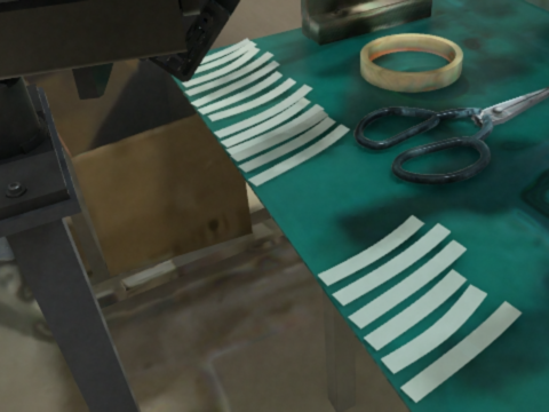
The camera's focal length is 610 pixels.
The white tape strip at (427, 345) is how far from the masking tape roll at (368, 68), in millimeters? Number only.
334
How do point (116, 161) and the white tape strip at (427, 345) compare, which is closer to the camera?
white tape strip at (427, 345)
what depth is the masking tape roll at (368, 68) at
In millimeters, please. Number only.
609
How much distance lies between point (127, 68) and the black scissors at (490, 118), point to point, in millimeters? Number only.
1075
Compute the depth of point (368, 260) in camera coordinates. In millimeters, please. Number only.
415
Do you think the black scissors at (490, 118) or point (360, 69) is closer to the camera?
black scissors at (490, 118)
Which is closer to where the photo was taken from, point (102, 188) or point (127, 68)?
point (102, 188)
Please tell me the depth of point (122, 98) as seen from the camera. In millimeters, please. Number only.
1472
